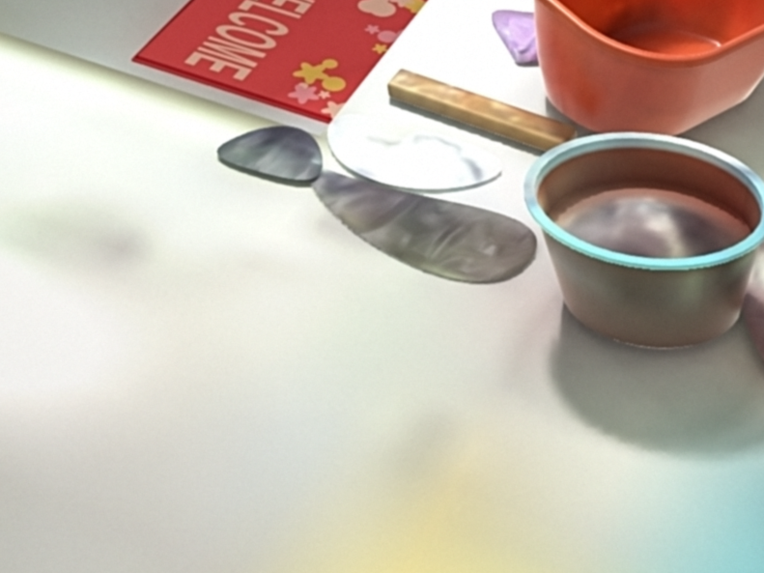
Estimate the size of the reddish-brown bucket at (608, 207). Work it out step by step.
Physical size ~ 18.5 cm
Opposite edges: (523, 191), (750, 276)
Size in pixels = sqrt((750 - 523)**2 + (276 - 191)**2) = 242 px
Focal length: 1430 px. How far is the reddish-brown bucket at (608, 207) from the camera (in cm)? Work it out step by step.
Distance = focal length * physical size / size in pixels = 1430 * 18.5 / 242 = 109.3 cm
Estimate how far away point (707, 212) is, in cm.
112.8
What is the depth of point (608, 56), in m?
1.235
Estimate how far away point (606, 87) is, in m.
1.262
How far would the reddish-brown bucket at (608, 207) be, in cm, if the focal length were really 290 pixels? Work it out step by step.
Distance = focal length * physical size / size in pixels = 290 * 18.5 / 242 = 22.2 cm
